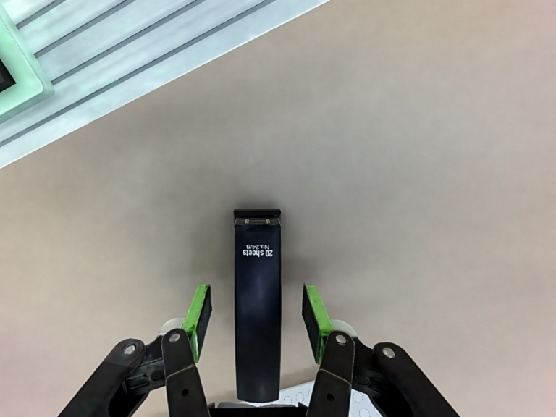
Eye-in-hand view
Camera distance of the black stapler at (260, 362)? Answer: 133 mm
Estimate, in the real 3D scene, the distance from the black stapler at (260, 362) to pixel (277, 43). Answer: 189 mm
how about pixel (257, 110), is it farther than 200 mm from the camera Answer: no
